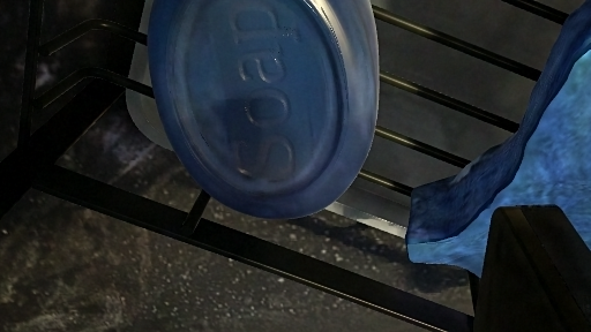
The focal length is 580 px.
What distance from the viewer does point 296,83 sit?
0.445 feet

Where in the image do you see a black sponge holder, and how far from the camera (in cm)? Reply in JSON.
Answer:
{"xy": [61, 134], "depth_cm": 16.7}

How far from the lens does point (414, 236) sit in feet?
0.513

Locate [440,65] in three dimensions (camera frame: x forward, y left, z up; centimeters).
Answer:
(18.4, -4.6, 3.2)

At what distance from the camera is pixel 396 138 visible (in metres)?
0.166

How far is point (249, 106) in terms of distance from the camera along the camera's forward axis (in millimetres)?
140

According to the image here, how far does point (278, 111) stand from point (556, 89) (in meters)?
0.061

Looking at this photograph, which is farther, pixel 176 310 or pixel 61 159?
pixel 176 310

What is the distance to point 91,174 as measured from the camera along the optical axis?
9.09 inches

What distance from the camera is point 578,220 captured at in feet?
0.459

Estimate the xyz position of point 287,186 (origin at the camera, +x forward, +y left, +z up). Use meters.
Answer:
(0.147, 0.002, -0.005)

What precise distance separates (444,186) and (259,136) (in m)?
0.059

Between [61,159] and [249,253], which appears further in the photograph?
[61,159]

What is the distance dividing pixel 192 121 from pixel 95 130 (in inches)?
3.69

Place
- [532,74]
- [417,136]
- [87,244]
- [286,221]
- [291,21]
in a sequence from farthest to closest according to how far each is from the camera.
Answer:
[87,244], [286,221], [417,136], [532,74], [291,21]

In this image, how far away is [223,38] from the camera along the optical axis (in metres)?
0.132

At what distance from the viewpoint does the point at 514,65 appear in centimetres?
15.1

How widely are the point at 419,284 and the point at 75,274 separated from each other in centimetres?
15.0
